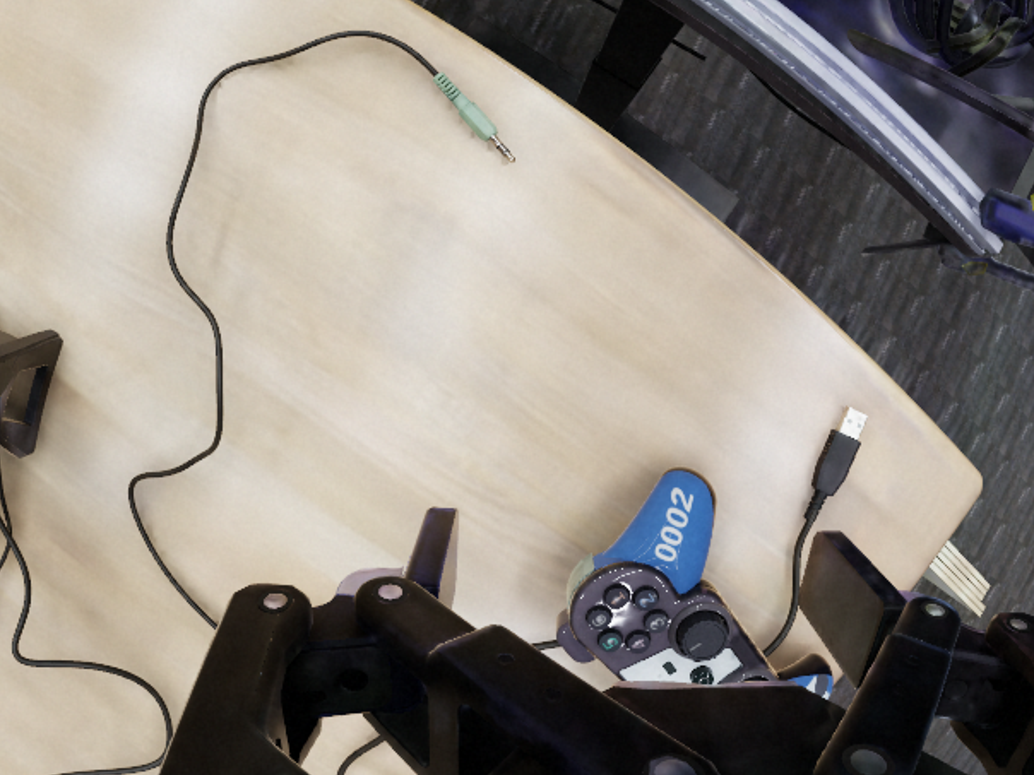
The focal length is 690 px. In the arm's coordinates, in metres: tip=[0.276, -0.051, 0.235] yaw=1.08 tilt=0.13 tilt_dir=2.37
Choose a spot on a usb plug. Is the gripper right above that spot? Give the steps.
Usb plug: at (831, 467)
Going straight down, the gripper lands at: (570, 431)
Error right in the image ≈ 0.124 m
Error up in the image ≈ -0.007 m
Image right, in the arm's axes = (cos(yaw), sin(yaw)) = (cos(1.08), sin(1.08)) = (0.471, 0.882)
Image up, in the arm's axes = (-sin(yaw), cos(yaw)) = (-0.882, 0.471)
Move = error right × image right + error up × image up = 0.124 × (0.471, 0.882) + (-0.007) × (-0.882, 0.471) = (0.065, 0.106) m
New position = tip + move = (0.276, -0.051) + (0.065, 0.106) = (0.341, 0.055) m
Distance to move = √(0.065² + 0.106²) = 0.124 m
Lined up (within 0.02 m)? 0.124 ≥ 0.02, so no
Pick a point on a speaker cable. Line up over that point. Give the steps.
Speaker cable: at (74, 662)
Going straight down, the gripper lands at: (570, 431)
Error right in the image ≈ -0.236 m
Error up in the image ≈ -0.121 m
Image right, in the arm's axes = (cos(yaw), sin(yaw)) = (cos(1.08), sin(1.08)) = (0.471, 0.882)
Image up, in the arm's axes = (-sin(yaw), cos(yaw)) = (-0.882, 0.471)
Move = error right × image right + error up × image up = -0.236 × (0.471, 0.882) + (-0.121) × (-0.882, 0.471) = (-0.004, -0.265) m
New position = tip + move = (0.276, -0.051) + (-0.004, -0.265) = (0.272, -0.316) m
Distance to move = √((-0.004)² + (-0.265)²) = 0.265 m
Lined up to begin with (within 0.02 m)? 0.265 ≥ 0.02, so no
